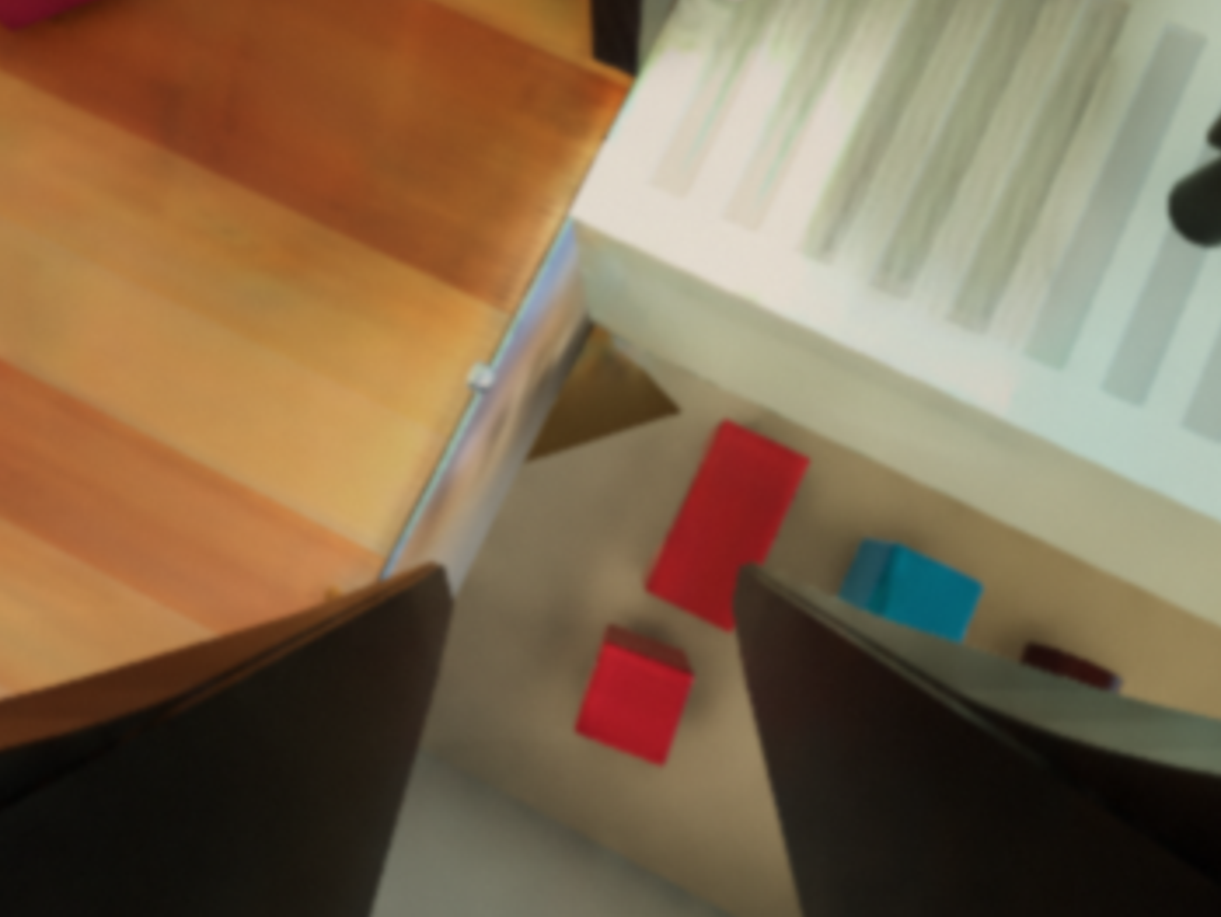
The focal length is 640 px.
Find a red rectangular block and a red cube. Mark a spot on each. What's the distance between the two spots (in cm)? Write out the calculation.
Red rectangular block: pixel (699, 538), depth: about 19.8 cm
Red cube: pixel (654, 699), depth: about 19.2 cm
Offset in the image plane: about 4.9 cm
Depth offset = 19.8 - 19.2 = 0.6 cm
Straight-line distance = sqrt(offset in the image plane^2 + depth offset^2) = sqrt(4.9^2 + 0.6^2) = 4.9 cm
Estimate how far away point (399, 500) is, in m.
0.14
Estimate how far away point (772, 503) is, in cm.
19.9
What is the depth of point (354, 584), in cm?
13.8
